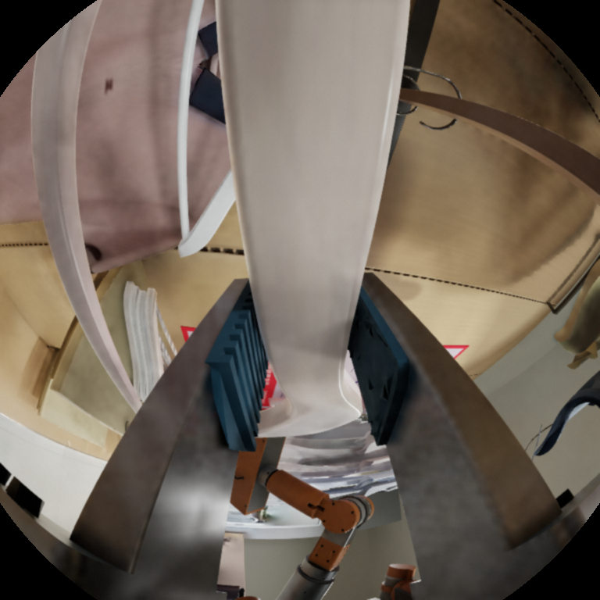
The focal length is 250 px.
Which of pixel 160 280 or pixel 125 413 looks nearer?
pixel 125 413

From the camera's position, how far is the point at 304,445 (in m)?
0.850

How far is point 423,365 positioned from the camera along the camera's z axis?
0.031m

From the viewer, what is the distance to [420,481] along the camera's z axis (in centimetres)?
2.6

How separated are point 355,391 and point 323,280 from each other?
93 millimetres

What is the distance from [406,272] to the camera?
20.23 inches

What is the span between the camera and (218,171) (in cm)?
25.4

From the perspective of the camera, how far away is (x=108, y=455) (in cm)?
111.4

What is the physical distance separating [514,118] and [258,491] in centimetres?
47.3

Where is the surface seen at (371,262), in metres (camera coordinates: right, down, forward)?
(0.146, -0.077, 0.491)

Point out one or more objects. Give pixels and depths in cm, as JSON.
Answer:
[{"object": "hanging blue shirt", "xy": [536, 454], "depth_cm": 12.0}, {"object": "white hanger", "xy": [221, 209], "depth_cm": 22.6}]

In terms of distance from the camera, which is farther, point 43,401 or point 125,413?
point 43,401

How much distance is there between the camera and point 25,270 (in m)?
0.420

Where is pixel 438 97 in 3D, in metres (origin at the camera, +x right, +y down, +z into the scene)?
(0.112, -0.164, 0.132)

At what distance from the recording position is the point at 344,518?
21.2 centimetres

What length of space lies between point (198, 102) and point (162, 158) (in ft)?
0.264

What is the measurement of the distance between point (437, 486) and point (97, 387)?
47.1 centimetres

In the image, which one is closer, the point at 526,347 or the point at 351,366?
the point at 351,366
